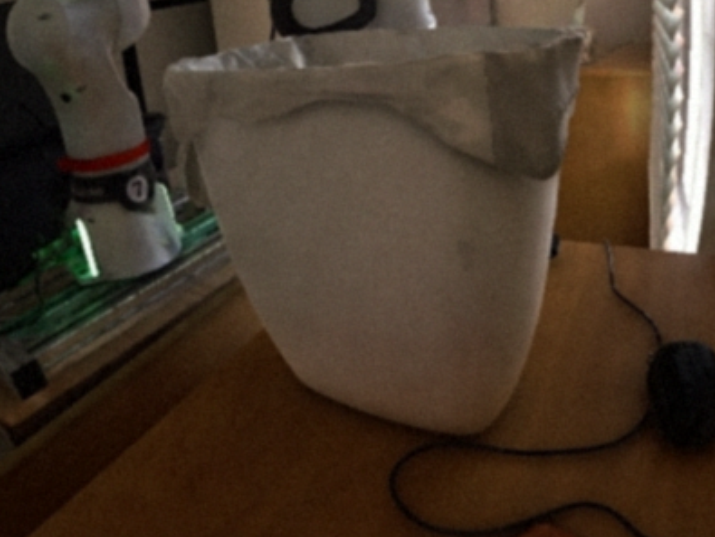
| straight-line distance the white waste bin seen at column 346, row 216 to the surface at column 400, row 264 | 4.3 cm. |
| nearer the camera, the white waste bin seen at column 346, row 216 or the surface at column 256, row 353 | The white waste bin seen at column 346, row 216. |
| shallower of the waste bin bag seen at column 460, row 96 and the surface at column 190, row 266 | The waste bin bag seen at column 460, row 96. |
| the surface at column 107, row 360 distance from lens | 62.3 cm. |
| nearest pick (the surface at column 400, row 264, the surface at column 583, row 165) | The surface at column 400, row 264. |
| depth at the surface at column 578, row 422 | 42.1 cm. |
